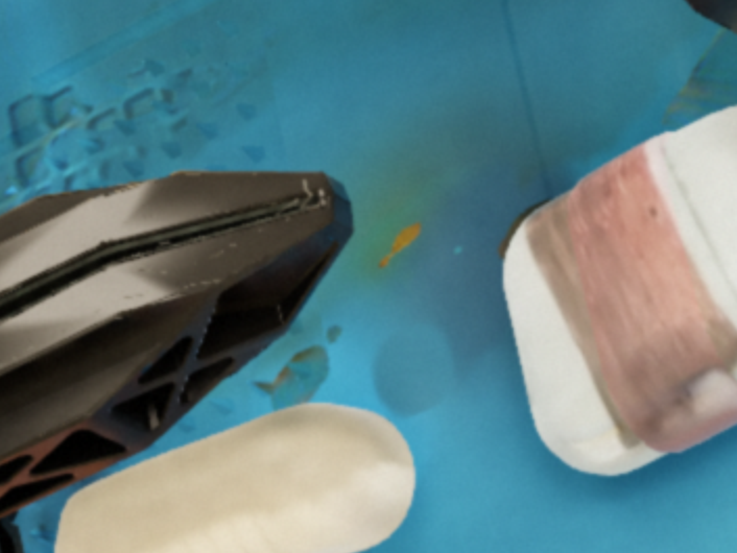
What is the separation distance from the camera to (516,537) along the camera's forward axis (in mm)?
627

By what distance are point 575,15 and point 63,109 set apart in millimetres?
103

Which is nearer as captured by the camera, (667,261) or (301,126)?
(667,261)

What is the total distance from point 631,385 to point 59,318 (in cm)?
9.6

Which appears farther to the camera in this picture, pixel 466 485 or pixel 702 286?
pixel 466 485

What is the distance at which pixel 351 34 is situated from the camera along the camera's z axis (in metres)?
0.669

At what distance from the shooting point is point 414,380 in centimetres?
64.3

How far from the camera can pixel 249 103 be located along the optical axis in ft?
2.238

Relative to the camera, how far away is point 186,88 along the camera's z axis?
691mm

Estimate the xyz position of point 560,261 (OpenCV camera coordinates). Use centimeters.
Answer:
(2.8, -0.2, 61.0)

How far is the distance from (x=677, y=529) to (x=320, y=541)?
0.056 metres

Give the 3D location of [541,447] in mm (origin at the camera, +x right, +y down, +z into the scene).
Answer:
(26, 26, 628)

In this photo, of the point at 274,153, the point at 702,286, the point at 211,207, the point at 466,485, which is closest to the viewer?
the point at 211,207

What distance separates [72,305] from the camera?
1.774 ft

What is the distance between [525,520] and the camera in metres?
0.626

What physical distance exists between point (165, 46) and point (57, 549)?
0.310 ft

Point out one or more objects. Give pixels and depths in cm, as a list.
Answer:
- earbud charging case (625, 272): 60.2 cm
- white case shell (180, 506): 63.4 cm

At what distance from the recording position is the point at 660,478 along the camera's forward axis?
24.22 inches
